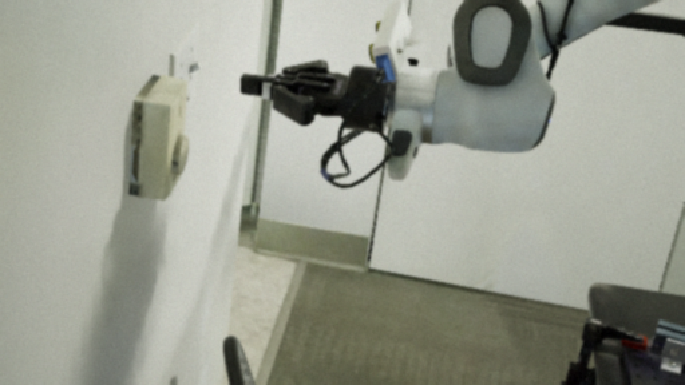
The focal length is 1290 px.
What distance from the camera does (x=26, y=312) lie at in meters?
1.093

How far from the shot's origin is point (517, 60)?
1.440 meters

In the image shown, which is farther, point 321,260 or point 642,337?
point 321,260

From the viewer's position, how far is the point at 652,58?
306.7 centimetres

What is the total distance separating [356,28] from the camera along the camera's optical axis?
3147mm

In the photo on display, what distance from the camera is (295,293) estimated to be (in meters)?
3.328

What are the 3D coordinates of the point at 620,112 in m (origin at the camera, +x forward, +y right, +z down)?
(3.145, 0.678, -0.194)

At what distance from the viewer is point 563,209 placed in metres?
3.292

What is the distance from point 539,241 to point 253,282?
75.3 cm

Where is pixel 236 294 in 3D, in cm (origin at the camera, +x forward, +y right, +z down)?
(330.0, -27.3, 26.2)

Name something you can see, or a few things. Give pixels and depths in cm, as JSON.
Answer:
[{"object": "beige thermostat", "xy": [155, 157], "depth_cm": 134.7}, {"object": "black chair", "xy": [240, 372], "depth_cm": 176.6}, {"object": "thermostat dial", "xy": [178, 147], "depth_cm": 136.0}]

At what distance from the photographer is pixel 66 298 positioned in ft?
3.961

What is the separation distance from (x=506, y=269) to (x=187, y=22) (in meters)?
2.034

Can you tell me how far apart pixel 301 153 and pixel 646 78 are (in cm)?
88.7

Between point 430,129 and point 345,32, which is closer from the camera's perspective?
point 430,129

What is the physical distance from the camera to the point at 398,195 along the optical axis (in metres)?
3.349

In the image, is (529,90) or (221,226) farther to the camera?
(221,226)

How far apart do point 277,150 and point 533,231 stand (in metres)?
0.695
